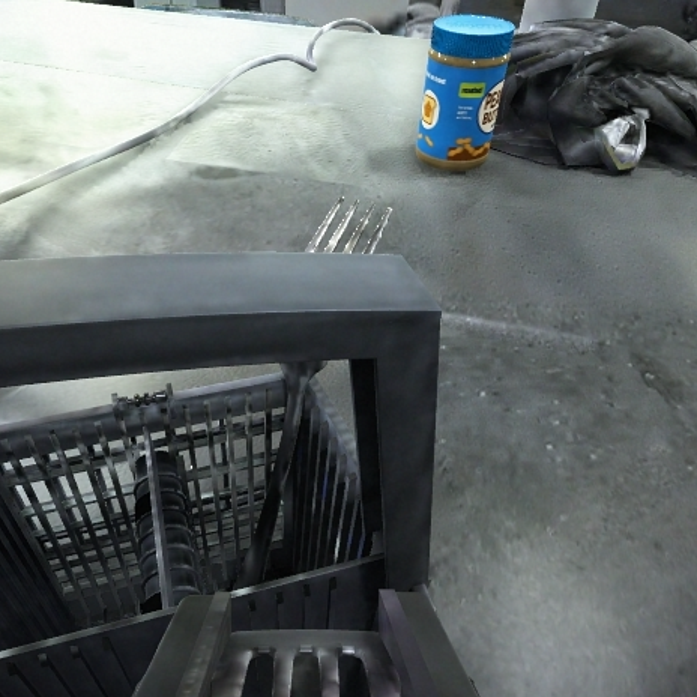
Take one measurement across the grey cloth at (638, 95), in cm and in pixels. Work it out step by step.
Physical size ≈ 14.9 cm
Opposite edges: (630, 171), (646, 25)
Apparent size = √((646 - 630)² + (171 - 25)²) = 147 px
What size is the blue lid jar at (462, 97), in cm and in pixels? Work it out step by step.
Physical size ≈ 10.2 cm
Opposite edges: (453, 171), (468, 58)
Apparent size = √((468 - 453)² + (171 - 58)²) = 114 px
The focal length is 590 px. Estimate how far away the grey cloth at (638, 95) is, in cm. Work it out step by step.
Distance = focal length · physical size / apparent size = 590 · 14.9 / 147 = 59.8 cm
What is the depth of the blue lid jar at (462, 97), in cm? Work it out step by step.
Distance = focal length · physical size / apparent size = 590 · 10.2 / 114 = 52.8 cm
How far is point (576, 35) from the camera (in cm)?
61.5
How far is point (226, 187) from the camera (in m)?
0.571
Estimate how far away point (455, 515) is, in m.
0.302
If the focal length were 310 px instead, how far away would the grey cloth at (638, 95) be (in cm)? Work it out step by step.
Distance = focal length · physical size / apparent size = 310 · 14.9 / 147 = 31.4 cm
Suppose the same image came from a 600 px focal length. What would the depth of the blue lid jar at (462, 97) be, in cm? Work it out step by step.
Distance = focal length · physical size / apparent size = 600 · 10.2 / 114 = 53.7 cm
